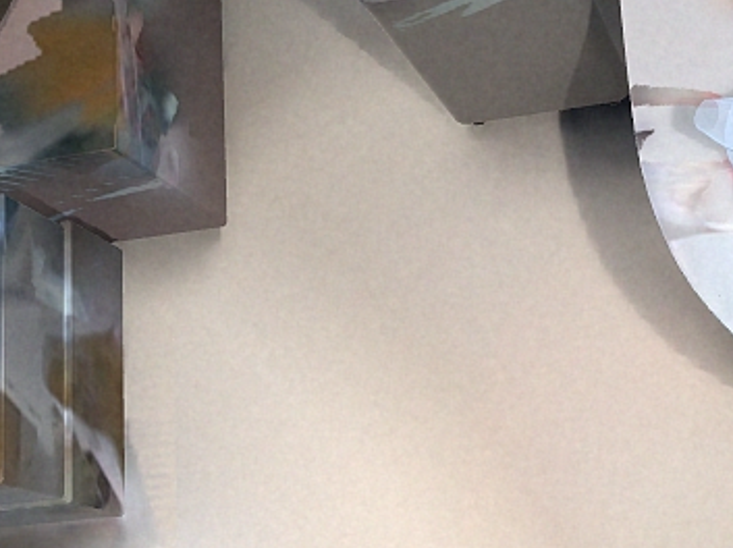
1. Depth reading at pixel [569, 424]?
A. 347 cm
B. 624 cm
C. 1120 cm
A. 347 cm
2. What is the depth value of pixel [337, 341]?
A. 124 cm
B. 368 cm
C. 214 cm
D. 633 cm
B. 368 cm
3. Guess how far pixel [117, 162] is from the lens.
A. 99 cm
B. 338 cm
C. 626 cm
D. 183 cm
B. 338 cm
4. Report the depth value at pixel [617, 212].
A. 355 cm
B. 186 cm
A. 355 cm
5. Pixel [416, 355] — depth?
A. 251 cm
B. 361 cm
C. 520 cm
B. 361 cm
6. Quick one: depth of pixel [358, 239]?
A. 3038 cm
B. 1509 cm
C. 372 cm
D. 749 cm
C. 372 cm
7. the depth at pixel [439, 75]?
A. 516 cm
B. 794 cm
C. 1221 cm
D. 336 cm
D. 336 cm
